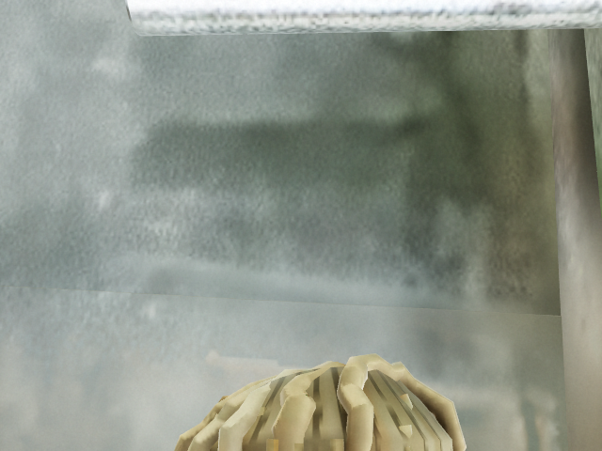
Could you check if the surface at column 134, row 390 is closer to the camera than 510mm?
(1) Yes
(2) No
(1) Yes
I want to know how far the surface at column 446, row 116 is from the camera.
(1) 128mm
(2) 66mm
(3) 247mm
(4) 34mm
(3) 247mm
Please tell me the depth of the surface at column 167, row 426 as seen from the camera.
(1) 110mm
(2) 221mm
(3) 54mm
(2) 221mm
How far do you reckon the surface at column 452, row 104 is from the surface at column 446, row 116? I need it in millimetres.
5mm.
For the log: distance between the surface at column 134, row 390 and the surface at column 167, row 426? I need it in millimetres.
18mm.
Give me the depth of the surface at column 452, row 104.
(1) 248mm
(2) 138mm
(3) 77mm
(1) 248mm
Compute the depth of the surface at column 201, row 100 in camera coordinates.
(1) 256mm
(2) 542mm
(1) 256mm
